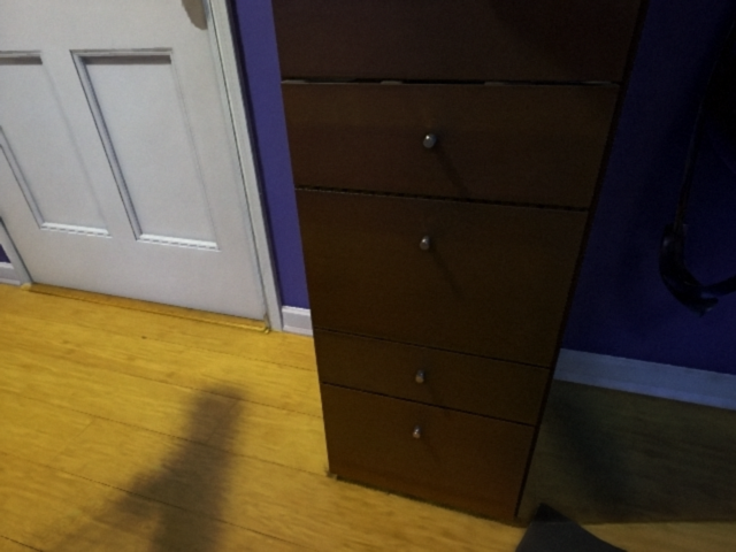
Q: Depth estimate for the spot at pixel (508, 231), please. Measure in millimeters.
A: 511
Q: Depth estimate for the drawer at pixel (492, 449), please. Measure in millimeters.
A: 705
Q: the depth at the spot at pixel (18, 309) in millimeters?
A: 1446
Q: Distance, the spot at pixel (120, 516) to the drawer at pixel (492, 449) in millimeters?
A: 707
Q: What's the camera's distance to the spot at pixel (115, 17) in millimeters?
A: 964
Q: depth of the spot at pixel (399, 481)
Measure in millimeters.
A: 818
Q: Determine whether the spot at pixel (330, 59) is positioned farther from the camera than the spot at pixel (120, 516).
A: No
